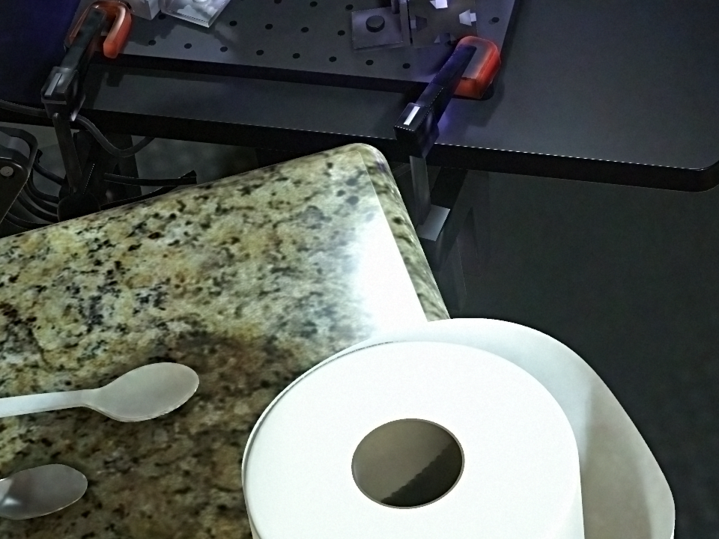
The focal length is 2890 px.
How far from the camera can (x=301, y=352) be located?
1.498 metres

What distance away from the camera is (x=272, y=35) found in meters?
1.967

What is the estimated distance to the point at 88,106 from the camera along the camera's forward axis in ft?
6.419

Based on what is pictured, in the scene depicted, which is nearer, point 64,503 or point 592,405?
point 592,405

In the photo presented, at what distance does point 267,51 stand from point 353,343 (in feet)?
1.635

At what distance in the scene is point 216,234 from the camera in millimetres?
1559

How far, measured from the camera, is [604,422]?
44.95 inches

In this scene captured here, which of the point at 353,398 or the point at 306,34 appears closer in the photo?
the point at 353,398

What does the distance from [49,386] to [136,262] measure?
3.63 inches

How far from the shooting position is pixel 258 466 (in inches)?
43.19

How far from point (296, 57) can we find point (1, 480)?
57.1 centimetres

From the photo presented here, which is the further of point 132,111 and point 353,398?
point 132,111

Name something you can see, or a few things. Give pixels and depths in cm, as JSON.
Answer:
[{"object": "white spoon", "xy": [123, 394], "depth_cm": 148.7}, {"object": "metal spoon", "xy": [28, 498], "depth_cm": 145.0}]

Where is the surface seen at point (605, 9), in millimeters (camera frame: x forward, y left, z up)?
(1971, -168, 177)

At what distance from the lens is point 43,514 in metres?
1.426

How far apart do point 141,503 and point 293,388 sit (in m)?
0.341

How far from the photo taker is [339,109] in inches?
76.05

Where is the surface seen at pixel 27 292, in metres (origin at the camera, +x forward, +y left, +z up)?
(1.545, 0.177, -0.012)
